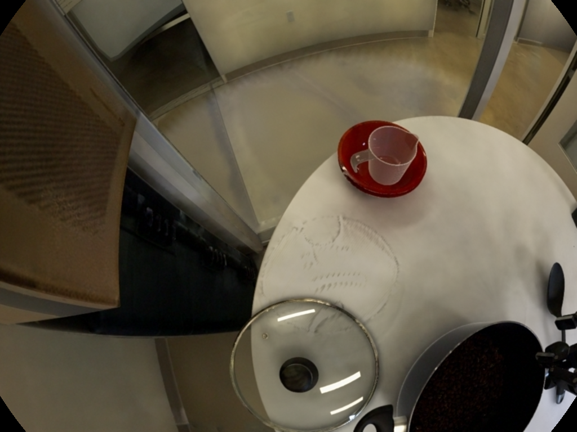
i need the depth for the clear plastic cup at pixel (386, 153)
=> Around 16.4 in.
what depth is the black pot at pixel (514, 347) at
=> Around 8.5 in.
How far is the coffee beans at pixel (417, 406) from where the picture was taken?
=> Around 9.7 in.
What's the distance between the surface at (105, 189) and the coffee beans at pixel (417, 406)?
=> Around 22.5 in.
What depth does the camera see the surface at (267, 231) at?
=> Around 46.7 in.
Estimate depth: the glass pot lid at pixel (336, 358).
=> Around 11.9 in.
